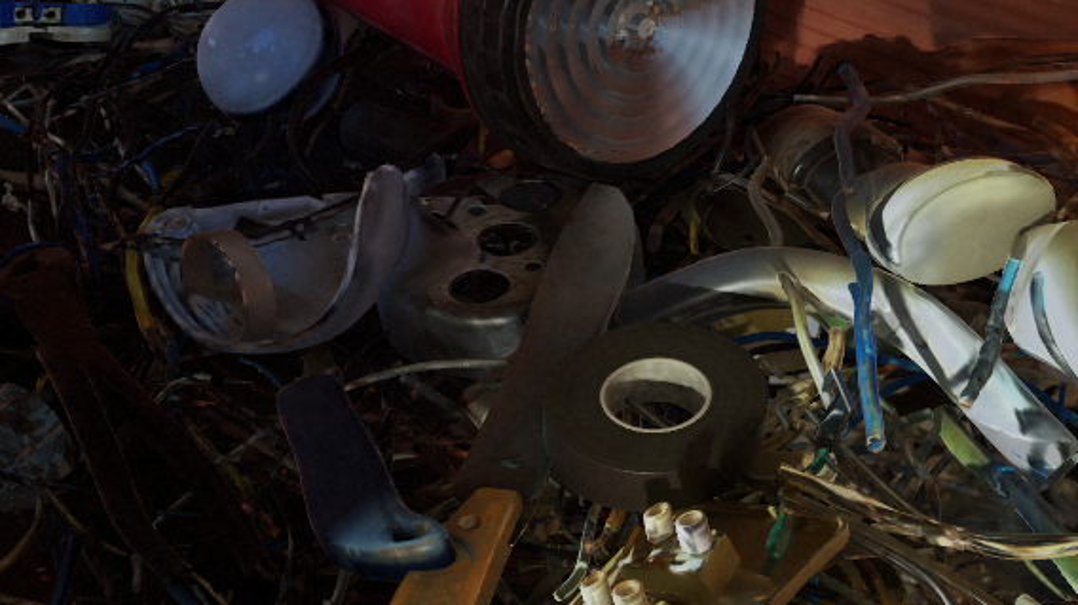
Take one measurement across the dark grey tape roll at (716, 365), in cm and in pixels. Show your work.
True span ~ 7.0 cm
Opposite edges: (542, 417), (766, 417)
Apparent span = 766 - 542 = 224 px
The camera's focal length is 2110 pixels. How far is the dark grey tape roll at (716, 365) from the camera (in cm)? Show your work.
Distance = focal length * true span / apparent span = 2110 * 7.0 / 224 = 65.9 cm
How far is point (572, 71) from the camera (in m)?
0.776
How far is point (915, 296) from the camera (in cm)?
70.5
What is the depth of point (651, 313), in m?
0.729
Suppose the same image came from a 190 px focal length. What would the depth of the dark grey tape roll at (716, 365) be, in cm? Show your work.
Distance = focal length * true span / apparent span = 190 * 7.0 / 224 = 5.9 cm
